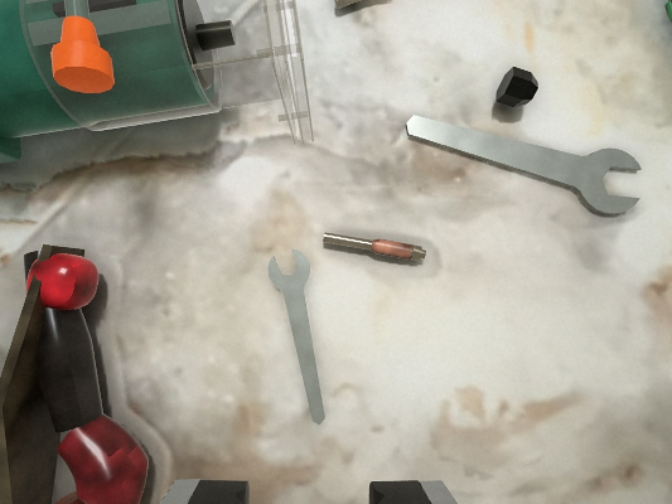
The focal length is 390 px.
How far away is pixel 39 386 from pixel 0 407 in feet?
0.08

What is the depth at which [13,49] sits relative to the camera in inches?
6.25

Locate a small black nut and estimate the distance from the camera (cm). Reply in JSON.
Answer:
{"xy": [515, 86], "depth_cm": 22.9}

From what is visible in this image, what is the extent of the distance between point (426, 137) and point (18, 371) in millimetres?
248

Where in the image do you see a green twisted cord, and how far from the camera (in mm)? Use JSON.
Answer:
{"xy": [671, 9], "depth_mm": 253}

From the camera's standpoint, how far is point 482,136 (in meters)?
0.24

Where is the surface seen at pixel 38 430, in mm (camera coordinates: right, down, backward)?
(-155, 93, -194)

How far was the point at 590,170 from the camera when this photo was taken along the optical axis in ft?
0.80

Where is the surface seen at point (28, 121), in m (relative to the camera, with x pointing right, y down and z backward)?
(-0.151, -0.064, -0.182)

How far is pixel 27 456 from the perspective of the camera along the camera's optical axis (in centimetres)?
18.7

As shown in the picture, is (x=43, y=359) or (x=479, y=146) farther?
(x=479, y=146)

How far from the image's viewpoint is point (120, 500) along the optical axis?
0.615 feet

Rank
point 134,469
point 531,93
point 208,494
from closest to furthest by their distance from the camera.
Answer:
1. point 208,494
2. point 134,469
3. point 531,93

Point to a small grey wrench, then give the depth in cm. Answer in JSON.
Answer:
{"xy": [299, 318], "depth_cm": 22.6}

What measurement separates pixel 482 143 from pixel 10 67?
0.798 ft

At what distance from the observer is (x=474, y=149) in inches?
9.44

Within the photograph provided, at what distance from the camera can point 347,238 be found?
0.743 feet

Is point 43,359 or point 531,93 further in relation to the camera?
point 531,93

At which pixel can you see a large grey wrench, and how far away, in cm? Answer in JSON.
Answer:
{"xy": [588, 180], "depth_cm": 24.4}

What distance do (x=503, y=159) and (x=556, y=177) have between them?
3.3 cm

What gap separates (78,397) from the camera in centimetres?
19.1
